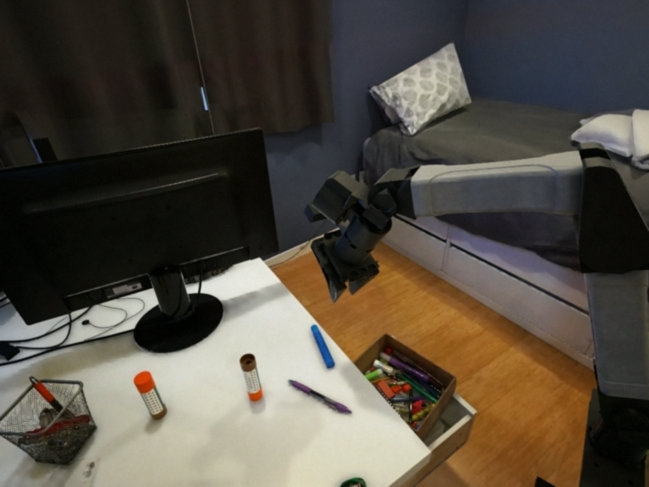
<question>Is the computer monitor seen at [216, 196] more distant from the camera than 50 centimetres?
A. Yes
B. No</question>
<answer>A. Yes</answer>
<question>Is point [350, 172] more distant from the camera than 500 centimetres?
A. No
B. Yes</question>
<answer>A. No</answer>
<question>Is the mesh pen holder seen at [70, 456] more distant from the camera than 32 centimetres?
A. Yes
B. No</question>
<answer>A. Yes</answer>
<question>Is the blue cylinder seen at [325, 353] more distant from the camera than 180 centimetres?
A. No
B. Yes</question>
<answer>A. No</answer>
<question>Is the black cables seen at [7, 354] more distant from the camera than 60 centimetres?
A. Yes
B. No</question>
<answer>A. Yes</answer>
